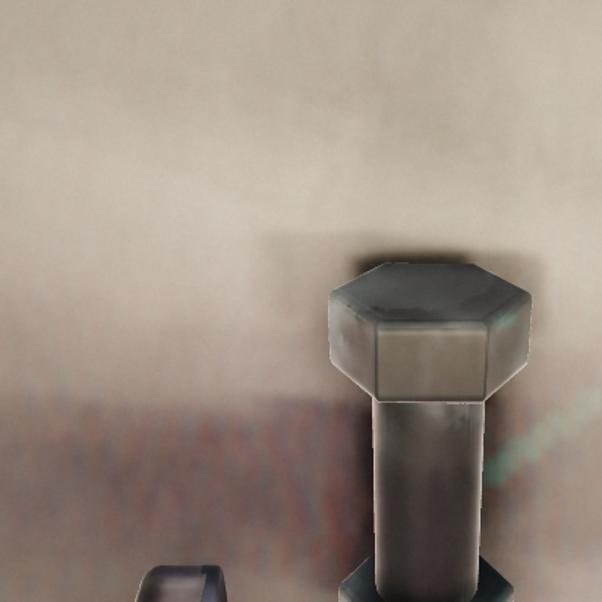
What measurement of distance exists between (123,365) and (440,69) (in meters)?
0.052

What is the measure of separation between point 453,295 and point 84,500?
0.194 feet

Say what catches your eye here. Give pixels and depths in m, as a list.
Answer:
- bolt (454, 318): 0.098 m

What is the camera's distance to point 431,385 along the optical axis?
10.0 centimetres

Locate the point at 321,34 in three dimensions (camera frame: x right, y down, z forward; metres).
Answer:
(0.002, -0.028, 0.108)

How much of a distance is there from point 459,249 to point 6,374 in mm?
58

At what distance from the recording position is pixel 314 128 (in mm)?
112

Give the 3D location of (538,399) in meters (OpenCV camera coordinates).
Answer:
(0.030, 0.012, 0.120)

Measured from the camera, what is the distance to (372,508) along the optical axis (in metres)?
0.129

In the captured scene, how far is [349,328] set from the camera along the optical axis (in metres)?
0.104

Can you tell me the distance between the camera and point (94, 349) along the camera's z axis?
0.124 meters

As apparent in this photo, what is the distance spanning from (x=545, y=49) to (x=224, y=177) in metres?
0.038

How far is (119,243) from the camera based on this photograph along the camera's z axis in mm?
119

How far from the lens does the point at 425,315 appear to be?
99mm

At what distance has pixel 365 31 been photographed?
10.7 centimetres
